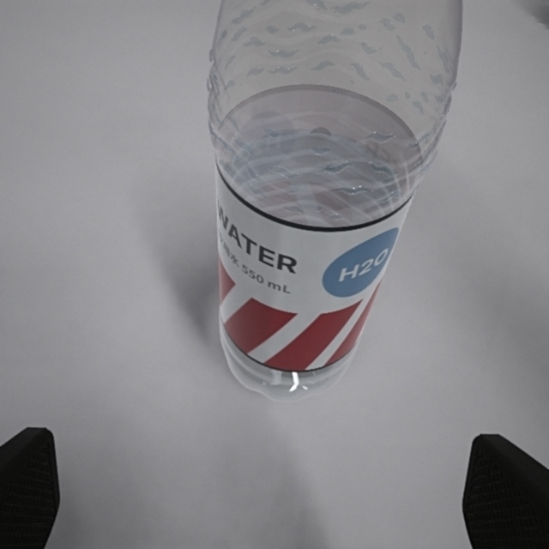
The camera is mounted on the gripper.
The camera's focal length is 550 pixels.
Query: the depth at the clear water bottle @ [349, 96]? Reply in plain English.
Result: 4.6 in.
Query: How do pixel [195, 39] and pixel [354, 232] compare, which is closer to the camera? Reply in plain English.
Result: Pixel [354, 232] is closer.
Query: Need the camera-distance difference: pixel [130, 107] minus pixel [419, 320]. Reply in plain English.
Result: It's 3.4 in farther away.
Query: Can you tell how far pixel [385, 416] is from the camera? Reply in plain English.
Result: Approximately 9.9 in.
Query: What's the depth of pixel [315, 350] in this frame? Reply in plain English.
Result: I'd estimate 8.1 in.
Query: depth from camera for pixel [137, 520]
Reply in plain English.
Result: About 8.7 in from the camera.
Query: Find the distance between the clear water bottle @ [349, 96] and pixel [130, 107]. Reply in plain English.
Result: Approximately 11.3 in.
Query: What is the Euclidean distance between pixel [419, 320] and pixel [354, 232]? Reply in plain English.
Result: About 5.8 in.
